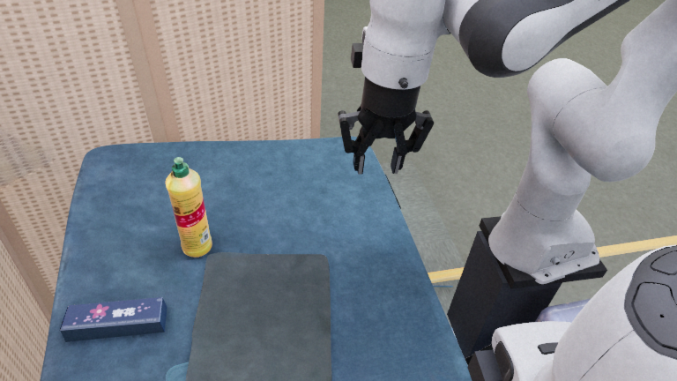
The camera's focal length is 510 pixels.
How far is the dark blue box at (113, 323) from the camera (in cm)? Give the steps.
True size ≈ 6.1 cm
Edges: (112, 301), (115, 336)
Apparent size = √((115 − 112)² + (336 − 301)²) = 35 px
Depth = focal length × true size / apparent size = 510 × 6.1 / 35 = 88.9 cm
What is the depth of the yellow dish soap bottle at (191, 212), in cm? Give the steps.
True size ≈ 5.6 cm
Edges: (174, 216), (205, 210)
Apparent size = √((205 − 174)² + (216 − 210)²) = 32 px
Depth = focal length × true size / apparent size = 510 × 5.6 / 32 = 89.2 cm
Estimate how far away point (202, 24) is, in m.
1.206
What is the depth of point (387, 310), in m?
0.951
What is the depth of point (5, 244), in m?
1.336
